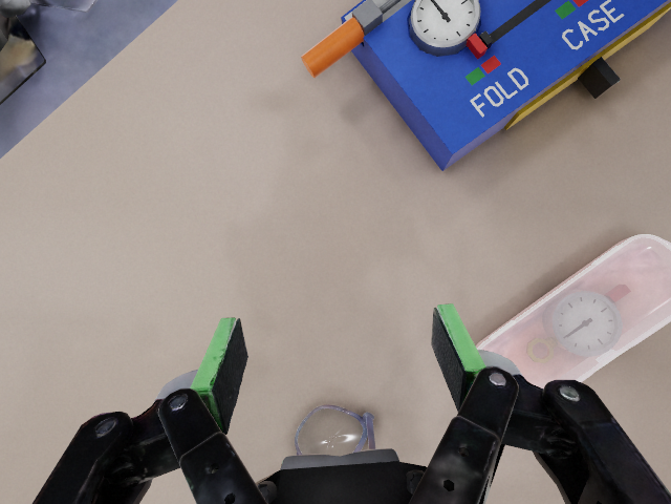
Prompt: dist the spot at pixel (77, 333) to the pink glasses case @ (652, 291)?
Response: roughly 18.0 inches

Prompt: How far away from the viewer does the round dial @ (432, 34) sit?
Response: roughly 9.1 inches

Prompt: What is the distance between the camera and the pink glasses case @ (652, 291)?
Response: roughly 8.5 inches

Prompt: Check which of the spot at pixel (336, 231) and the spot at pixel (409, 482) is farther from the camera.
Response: the spot at pixel (336, 231)

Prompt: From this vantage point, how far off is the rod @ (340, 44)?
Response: roughly 9.5 inches

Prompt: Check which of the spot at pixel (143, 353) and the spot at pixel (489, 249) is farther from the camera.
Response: the spot at pixel (143, 353)

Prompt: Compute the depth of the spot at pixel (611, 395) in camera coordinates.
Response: roughly 9.8 inches

